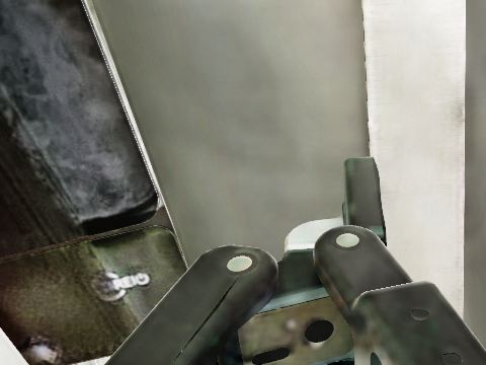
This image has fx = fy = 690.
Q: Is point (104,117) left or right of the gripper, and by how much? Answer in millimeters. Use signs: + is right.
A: -93
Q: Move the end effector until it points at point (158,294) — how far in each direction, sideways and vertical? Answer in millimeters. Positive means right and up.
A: (-85, -54)
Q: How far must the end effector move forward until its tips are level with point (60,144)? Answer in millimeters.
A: 31
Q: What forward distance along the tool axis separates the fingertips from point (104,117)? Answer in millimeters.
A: 32
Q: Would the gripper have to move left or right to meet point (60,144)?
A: left
